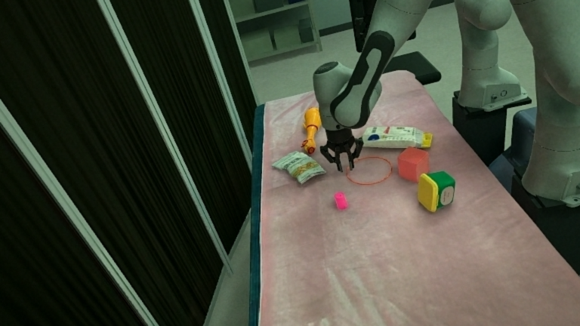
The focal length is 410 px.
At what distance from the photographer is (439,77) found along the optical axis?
2.29m

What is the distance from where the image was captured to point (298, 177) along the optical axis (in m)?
1.32

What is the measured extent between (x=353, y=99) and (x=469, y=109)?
657 mm

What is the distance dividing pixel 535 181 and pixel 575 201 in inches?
3.79

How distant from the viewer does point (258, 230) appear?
3.920 ft

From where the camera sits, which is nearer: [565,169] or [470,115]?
[565,169]

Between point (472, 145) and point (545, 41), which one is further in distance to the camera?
point (472, 145)

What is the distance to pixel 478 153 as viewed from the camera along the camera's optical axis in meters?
1.52

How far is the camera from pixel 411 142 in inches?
52.15

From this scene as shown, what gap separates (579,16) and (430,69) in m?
1.60

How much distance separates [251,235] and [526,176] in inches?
29.87

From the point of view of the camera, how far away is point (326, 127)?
115.4 centimetres

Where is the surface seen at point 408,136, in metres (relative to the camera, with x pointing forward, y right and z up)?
(1.369, 0.398, 0.090)

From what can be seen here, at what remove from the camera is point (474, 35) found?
1.34 meters

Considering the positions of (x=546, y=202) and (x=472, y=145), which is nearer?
(x=546, y=202)

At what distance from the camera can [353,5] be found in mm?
2423

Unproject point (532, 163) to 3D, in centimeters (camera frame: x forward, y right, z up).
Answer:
(103.1, 61.0, -0.1)
